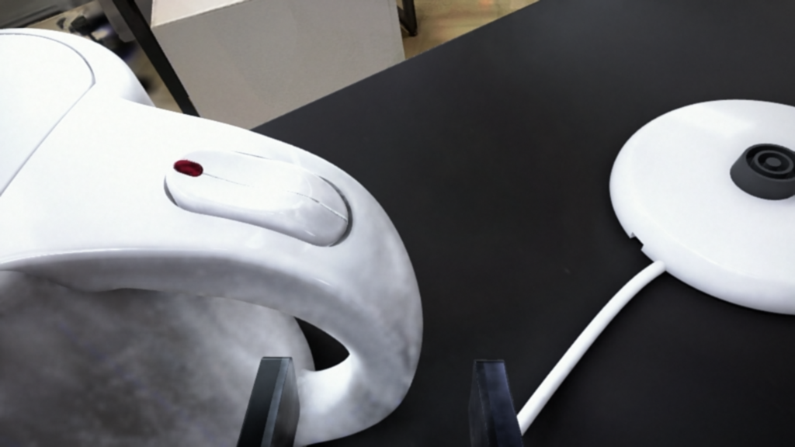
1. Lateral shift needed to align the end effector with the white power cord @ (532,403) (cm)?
It's 5.8 centimetres to the right.
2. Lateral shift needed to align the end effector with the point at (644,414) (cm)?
It's 10.3 centimetres to the right.
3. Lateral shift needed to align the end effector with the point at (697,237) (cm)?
It's 14.1 centimetres to the right.
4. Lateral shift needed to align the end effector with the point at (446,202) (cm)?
It's 3.1 centimetres to the right.
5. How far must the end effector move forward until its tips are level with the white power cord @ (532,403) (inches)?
1.8 inches from the fingertips.
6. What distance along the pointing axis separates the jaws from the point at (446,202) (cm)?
Approx. 16.5 centimetres.
